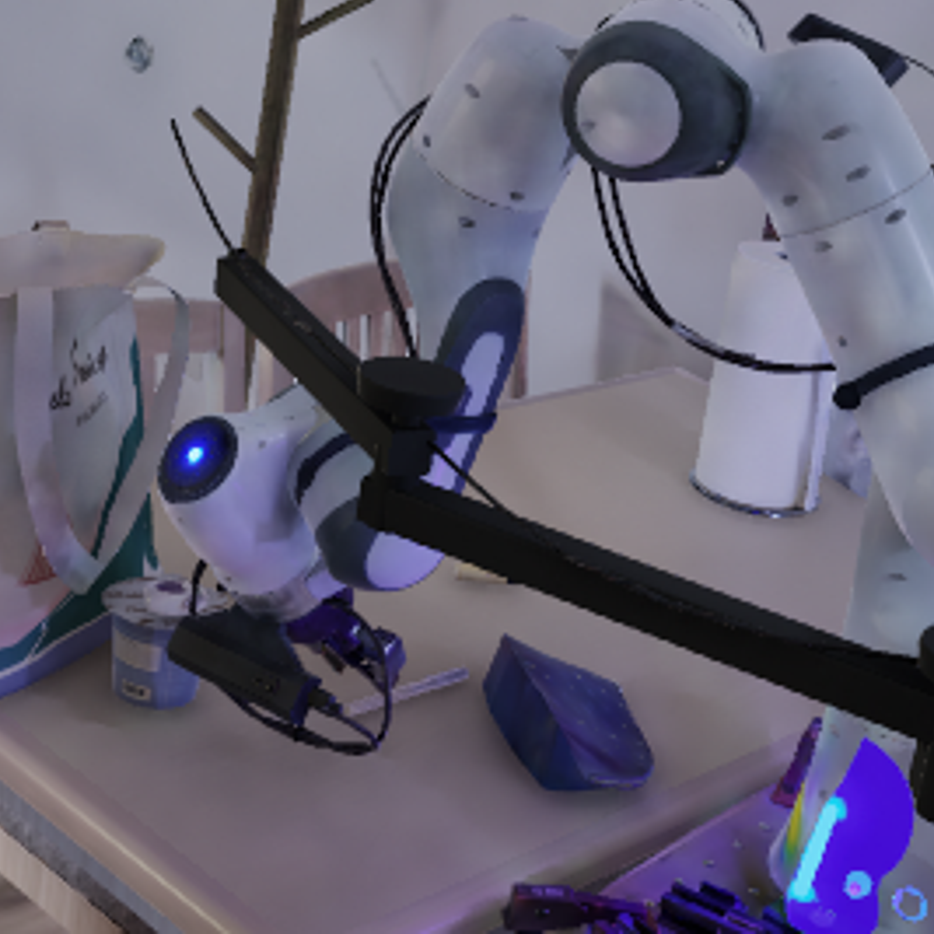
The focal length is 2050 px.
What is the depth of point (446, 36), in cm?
304.6
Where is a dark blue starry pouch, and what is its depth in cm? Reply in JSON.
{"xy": [540, 718], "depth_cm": 170.6}
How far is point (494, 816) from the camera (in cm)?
163.8
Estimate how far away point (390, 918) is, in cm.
148.3
